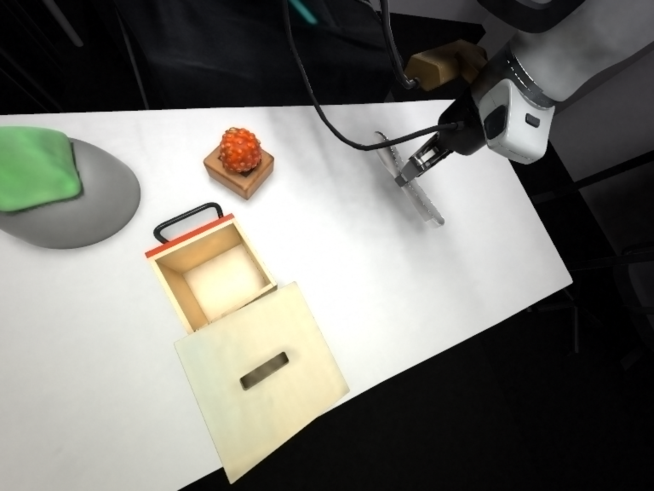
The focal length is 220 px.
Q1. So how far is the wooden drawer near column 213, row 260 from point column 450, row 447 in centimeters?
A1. 149.2 centimeters

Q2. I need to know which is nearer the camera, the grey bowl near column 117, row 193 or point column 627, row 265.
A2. The grey bowl near column 117, row 193

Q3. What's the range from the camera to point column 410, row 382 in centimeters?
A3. 114.1 centimeters

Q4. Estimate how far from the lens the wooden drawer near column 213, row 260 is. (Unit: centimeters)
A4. 35.8 centimeters

